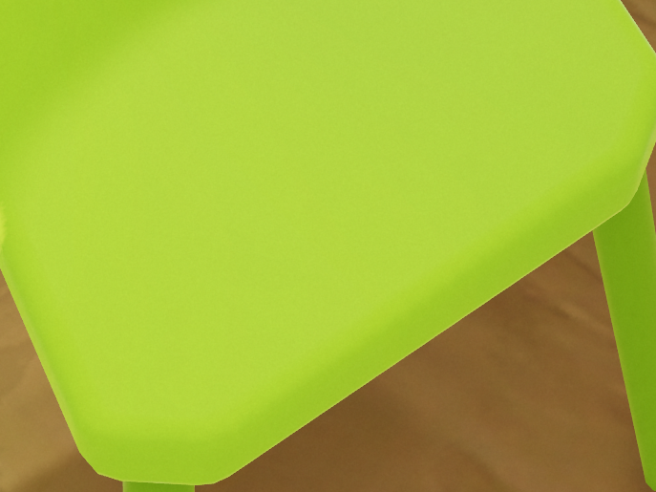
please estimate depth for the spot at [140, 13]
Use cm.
The spot at [140, 13] sits about 85.2 centimeters away.
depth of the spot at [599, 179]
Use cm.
Maybe 81.4 centimeters.
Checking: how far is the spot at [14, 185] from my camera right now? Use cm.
81.2 centimeters from the camera.
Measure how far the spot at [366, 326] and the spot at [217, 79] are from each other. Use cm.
It's about 10.3 centimeters.
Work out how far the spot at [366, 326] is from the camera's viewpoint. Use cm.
Looks like 78.2 centimeters.
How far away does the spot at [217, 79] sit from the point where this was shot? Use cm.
Roughly 83.6 centimeters.
